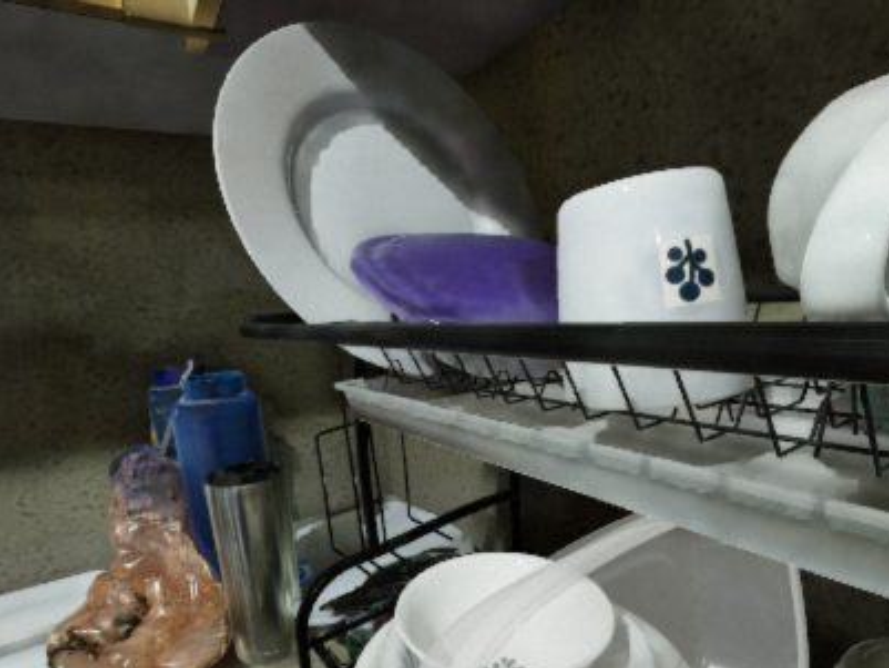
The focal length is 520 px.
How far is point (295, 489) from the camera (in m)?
0.841
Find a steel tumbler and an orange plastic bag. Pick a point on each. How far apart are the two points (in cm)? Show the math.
Steel tumbler: at (256, 618), depth ≈ 50.1 cm
Orange plastic bag: at (156, 633), depth ≈ 49.9 cm
Difference across the image ≈ 9.6 cm
Depth difference = 50.1 - 49.9 = 0.2 cm
Total distance = √(difference across the image² + depth difference²) = √(9.6² + 0.2²) = 9.6 cm
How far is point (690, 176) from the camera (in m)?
0.207
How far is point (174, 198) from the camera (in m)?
0.703
